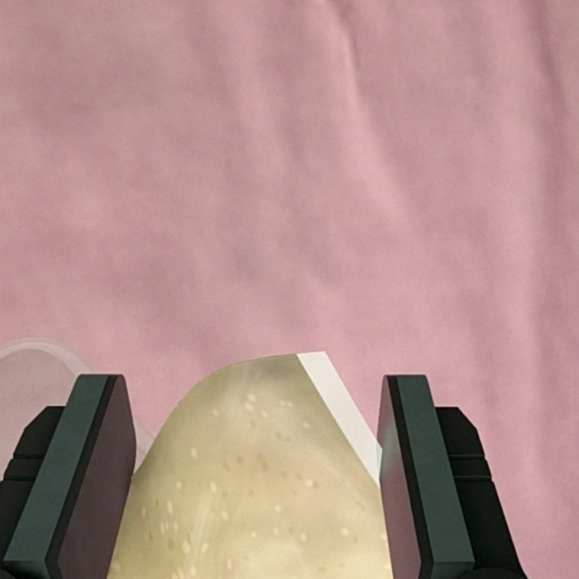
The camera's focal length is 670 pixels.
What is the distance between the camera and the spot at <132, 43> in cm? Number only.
22.4
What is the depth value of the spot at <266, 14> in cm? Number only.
23.9
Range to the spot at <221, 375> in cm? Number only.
10.6
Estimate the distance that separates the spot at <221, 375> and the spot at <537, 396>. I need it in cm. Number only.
22.5
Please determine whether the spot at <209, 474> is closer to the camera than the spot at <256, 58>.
Yes.
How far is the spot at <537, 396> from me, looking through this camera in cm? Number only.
29.3
